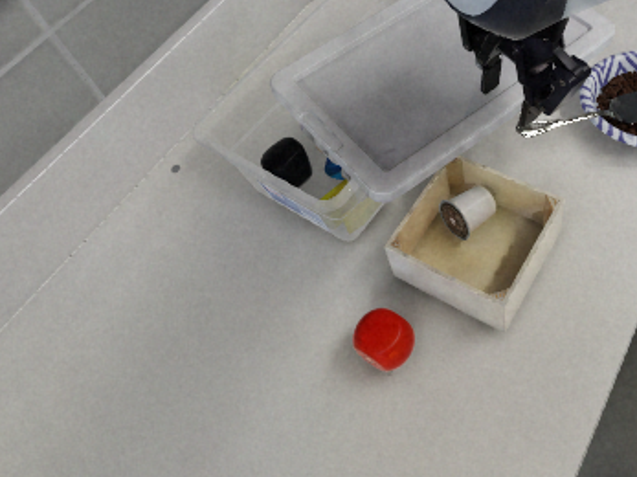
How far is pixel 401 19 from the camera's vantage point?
660mm

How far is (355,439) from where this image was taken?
572 millimetres

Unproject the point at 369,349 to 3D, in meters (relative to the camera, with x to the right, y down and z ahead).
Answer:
(0.049, 0.101, 0.561)

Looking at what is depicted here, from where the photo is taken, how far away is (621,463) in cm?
124.0

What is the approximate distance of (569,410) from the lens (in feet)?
1.735

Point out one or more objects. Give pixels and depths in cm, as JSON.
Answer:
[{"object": "blue patterned paper bowl", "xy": [606, 70], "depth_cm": 66.8}, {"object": "coffee pod", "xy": [463, 208], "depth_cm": 60.6}, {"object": "cream wooden crate", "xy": [450, 268], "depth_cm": 62.2}]

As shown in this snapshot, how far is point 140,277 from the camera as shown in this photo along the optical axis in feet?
2.388

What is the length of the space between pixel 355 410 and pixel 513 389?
149 millimetres

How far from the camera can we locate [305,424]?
59.2 cm

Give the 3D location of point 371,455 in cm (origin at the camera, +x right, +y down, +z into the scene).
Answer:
(5.1, 19.5, 56.0)

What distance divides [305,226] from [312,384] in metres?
0.183

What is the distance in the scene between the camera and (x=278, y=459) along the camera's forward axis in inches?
22.95

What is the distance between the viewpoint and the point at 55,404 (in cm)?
67.4

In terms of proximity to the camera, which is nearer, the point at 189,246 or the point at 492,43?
the point at 492,43

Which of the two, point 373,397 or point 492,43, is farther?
point 373,397

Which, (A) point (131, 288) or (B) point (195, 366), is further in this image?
(A) point (131, 288)

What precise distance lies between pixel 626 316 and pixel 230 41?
0.597m

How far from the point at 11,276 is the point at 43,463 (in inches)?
7.91
